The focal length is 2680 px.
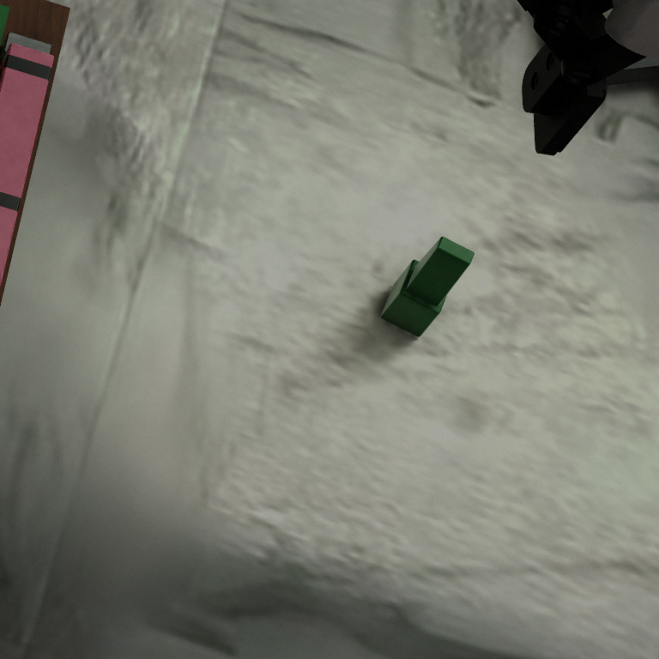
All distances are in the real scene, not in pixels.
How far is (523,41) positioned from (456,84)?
4.6cm

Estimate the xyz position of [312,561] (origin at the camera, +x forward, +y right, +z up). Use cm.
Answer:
(112.0, -0.7, -9.7)

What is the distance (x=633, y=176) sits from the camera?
1256mm

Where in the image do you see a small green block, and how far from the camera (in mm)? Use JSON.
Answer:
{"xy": [405, 305], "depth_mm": 1163}

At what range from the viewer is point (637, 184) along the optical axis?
4.117 ft

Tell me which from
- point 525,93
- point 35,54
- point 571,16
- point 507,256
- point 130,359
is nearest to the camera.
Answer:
point 571,16

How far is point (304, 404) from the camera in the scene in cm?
115.0

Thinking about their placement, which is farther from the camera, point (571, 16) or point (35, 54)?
point (35, 54)

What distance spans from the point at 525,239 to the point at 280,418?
0.514ft

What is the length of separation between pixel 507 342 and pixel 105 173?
7.64 inches

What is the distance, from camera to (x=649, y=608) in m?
1.162

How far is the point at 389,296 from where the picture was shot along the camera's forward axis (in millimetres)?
1183

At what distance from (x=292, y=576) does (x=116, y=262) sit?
15.6 cm

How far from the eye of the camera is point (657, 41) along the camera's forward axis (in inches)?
29.59

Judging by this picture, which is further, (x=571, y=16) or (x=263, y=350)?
(x=263, y=350)

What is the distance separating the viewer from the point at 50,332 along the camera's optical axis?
1.126 metres

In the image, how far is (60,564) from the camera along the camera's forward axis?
1084mm

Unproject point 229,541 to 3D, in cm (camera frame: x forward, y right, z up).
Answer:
(111.2, -4.2, -8.8)
